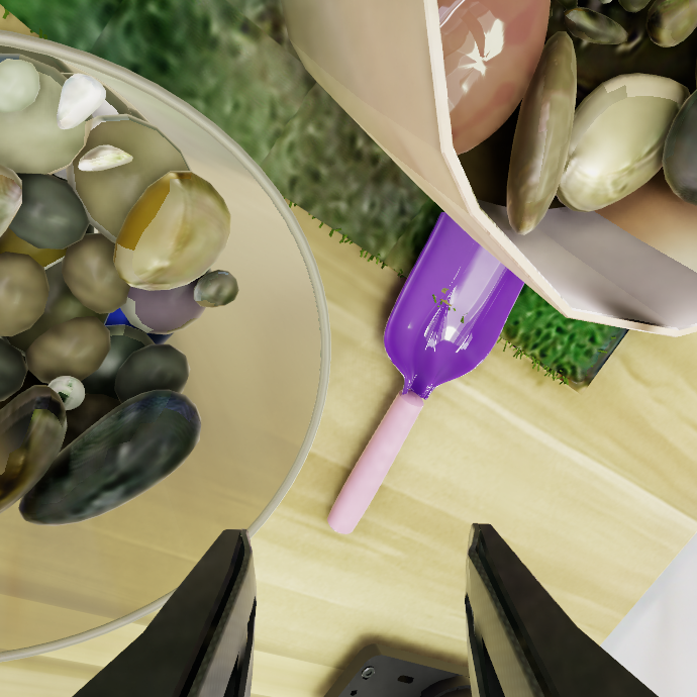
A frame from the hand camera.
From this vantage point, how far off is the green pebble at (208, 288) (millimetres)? 251 millimetres
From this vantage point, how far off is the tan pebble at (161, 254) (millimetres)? 231 millimetres
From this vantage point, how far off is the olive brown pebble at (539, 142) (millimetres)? 221 millimetres
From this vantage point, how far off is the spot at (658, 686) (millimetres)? 628 millimetres
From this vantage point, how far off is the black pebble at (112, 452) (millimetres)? 238 millimetres
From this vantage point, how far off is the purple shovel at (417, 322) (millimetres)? 397 millimetres
